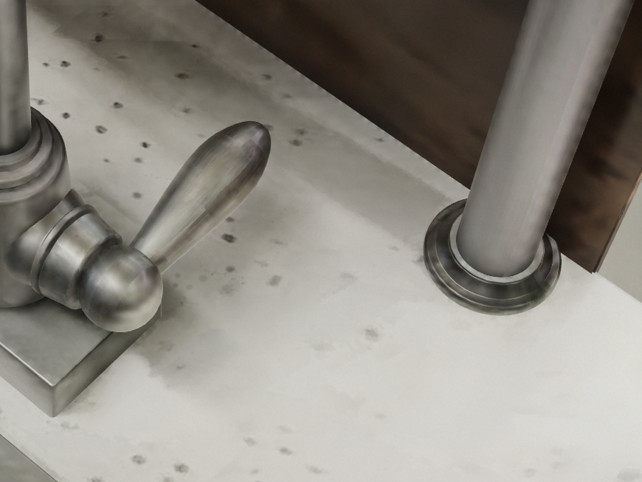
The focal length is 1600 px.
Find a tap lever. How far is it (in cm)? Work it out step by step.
Pixel: (203, 193)
Edge pixels: (80, 308), (222, 129)
Span in the image = √((222 − 80)² + (308 − 129)²) = 228 px
Real span ≈ 6.9 cm
Distance = focal length × real span ÷ span in the image = 1600 × 6.9 ÷ 228 = 48.4 cm
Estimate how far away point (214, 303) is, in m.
0.517
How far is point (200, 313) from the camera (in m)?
0.514
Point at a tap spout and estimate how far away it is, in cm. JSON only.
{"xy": [9, 125], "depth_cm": 43.8}
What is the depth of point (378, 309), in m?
0.521
